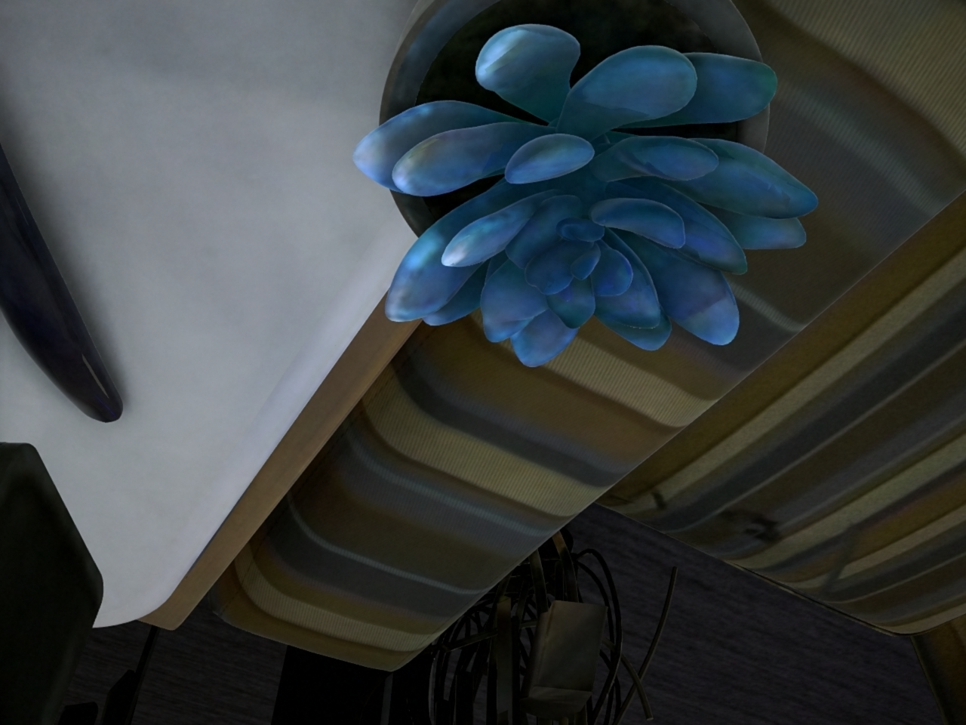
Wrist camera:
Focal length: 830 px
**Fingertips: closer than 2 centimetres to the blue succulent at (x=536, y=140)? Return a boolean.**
false

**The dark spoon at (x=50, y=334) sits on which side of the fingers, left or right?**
left

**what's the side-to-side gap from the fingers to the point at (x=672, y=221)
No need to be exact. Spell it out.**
right by two centimetres

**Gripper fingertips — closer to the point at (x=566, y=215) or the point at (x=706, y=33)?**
the point at (x=566, y=215)

